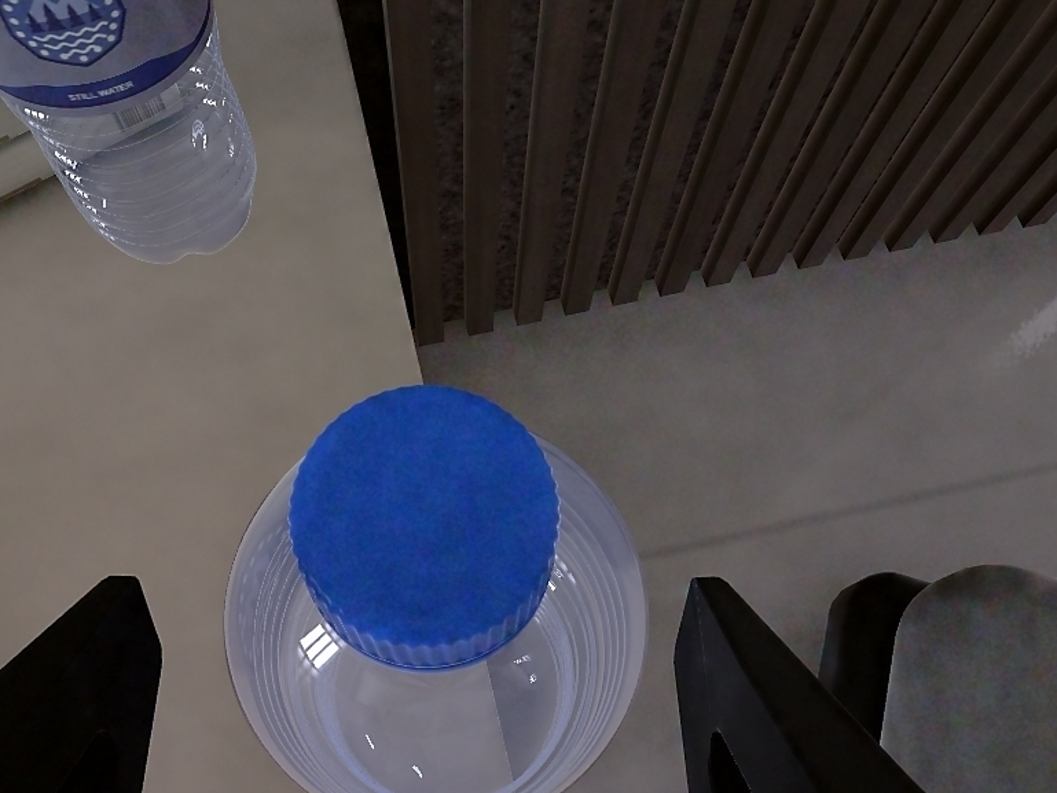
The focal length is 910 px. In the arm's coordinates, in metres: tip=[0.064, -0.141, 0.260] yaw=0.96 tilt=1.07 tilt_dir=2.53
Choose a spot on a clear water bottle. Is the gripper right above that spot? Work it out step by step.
Clear water bottle: pixel (128, 80)
Spot straight below the gripper: (444, 726)
Gap right in the image ≈ -0.084 m
Gap up in the image ≈ 0.156 m
Image right, in the arm's axes = (cos(yaw), sin(yaw)) = (cos(0.96), sin(0.96)) = (0.574, 0.819)
Image up, in the arm's axes = (-sin(yaw), cos(yaw)) = (-0.819, 0.574)
Move = gap right · image right + gap up · image up = -0.084 · (0.574, 0.819) + 0.156 · (-0.819, 0.574) = (-0.176, 0.021) m
New position = tip + move = (0.064, -0.141) + (-0.176, 0.021) = (-0.112, -0.120) m
Distance to move = √((-0.176)² + 0.021²) = 0.177 m
Lined up (within 0.02 m)? 0.177 ≥ 0.02, so no
